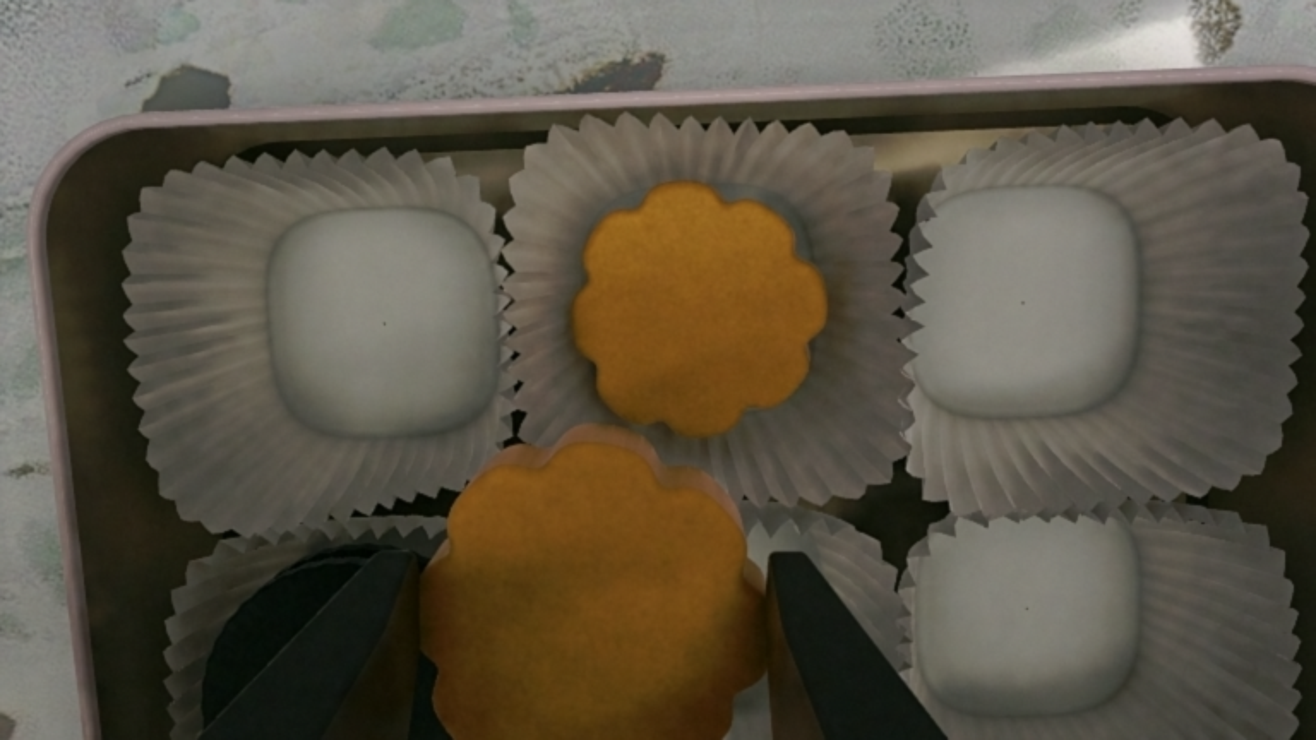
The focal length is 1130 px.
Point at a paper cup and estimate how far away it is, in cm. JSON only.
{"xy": [1200, 365], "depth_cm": 18.4}
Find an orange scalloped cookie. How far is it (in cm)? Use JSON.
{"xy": [657, 340], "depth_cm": 18.4}
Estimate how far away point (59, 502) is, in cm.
15.1
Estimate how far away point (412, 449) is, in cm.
19.9
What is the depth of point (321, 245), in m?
0.199
